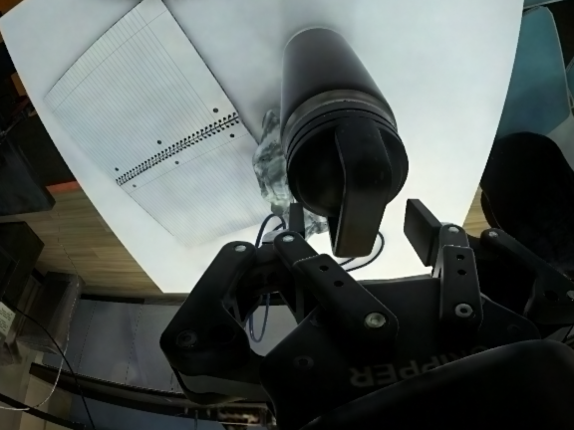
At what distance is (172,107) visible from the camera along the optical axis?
0.383 meters

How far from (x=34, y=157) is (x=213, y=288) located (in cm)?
184.5

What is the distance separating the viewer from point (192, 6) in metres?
0.289

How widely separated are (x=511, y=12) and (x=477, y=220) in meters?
1.693

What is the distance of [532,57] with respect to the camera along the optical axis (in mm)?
509

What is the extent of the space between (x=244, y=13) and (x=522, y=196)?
72.0 centimetres

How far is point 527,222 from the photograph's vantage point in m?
0.575

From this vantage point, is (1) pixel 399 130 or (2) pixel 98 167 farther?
(2) pixel 98 167

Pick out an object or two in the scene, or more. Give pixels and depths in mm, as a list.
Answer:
- dark water bottle (312, 75): 201 mm
- spiral notebook (101, 90): 353 mm

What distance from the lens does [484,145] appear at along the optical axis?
432 mm

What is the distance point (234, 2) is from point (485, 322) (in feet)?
1.222

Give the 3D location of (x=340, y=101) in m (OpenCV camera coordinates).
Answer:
(0.032, -0.068, 0.172)

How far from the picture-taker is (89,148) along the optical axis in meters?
0.426

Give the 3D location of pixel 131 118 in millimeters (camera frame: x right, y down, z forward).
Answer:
(-230, -140, 392)

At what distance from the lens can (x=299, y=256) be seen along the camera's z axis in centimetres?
10.7

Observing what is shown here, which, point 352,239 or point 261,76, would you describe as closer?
point 352,239

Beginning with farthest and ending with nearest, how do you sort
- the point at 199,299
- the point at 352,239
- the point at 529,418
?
the point at 352,239 → the point at 199,299 → the point at 529,418

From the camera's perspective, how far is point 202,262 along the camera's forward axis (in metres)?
0.669
